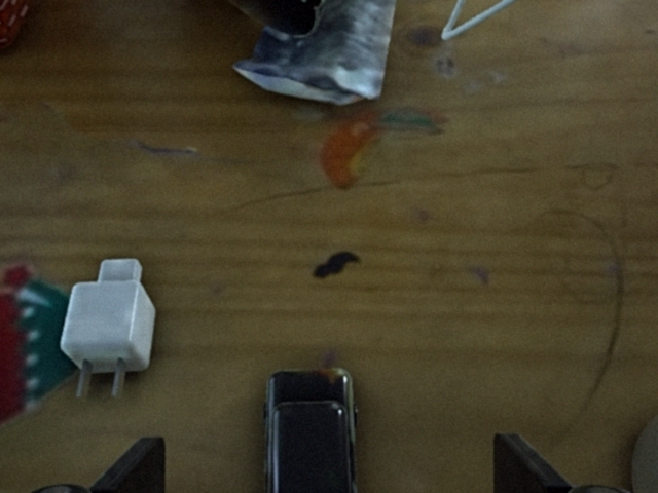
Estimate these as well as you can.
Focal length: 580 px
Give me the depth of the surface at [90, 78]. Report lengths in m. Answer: About 0.318 m
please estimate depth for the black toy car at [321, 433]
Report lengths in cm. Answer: About 19.0 cm
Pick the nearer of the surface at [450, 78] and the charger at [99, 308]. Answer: The charger at [99, 308]
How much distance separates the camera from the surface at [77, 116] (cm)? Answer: About 30.2 cm
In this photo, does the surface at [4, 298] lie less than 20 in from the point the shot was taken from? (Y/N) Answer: Y
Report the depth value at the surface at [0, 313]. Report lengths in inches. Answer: About 9.5 in
